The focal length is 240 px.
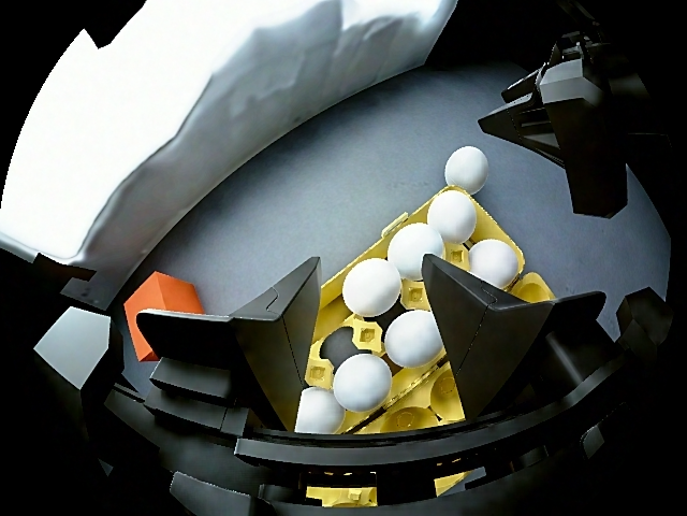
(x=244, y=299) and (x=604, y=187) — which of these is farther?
(x=244, y=299)

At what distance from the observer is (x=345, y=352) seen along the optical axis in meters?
0.18

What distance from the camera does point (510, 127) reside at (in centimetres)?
10.8

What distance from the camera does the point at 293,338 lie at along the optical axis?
0.227ft

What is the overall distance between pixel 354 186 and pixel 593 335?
0.720 ft

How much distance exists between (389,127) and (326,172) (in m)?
0.10

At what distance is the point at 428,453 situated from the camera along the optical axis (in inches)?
1.03

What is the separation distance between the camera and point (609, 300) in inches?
6.08

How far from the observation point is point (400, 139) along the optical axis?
0.790 feet

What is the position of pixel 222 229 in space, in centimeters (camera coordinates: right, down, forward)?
(-12.9, -3.0, 23.1)

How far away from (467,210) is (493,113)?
0.07 metres

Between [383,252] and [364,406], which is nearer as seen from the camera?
[364,406]

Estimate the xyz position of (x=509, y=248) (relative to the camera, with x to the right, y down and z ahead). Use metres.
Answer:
(0.117, -0.006, 0.140)

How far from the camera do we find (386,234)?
17.2 centimetres

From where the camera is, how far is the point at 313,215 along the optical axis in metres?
0.22

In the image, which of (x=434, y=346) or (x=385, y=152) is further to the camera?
(x=385, y=152)

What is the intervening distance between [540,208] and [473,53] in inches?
14.71
